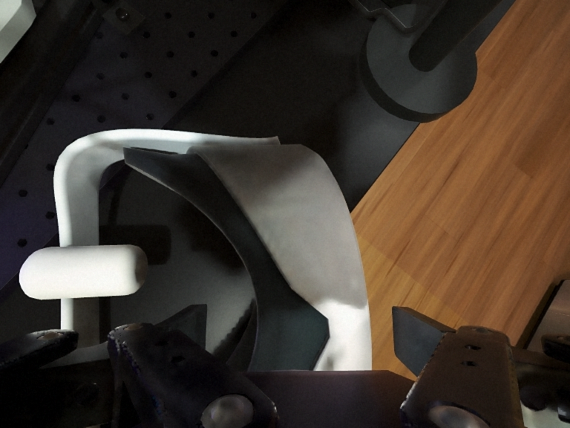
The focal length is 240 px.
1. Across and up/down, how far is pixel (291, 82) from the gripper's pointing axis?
0.001 m to the left, then 0.186 m up
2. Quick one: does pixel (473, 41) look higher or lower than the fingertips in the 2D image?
higher
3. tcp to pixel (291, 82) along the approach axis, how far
~0.073 m
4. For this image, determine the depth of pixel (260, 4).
~0.217 m
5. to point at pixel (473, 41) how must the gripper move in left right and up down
0.188 m to the right, then 0.247 m up
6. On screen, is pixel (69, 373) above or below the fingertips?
below
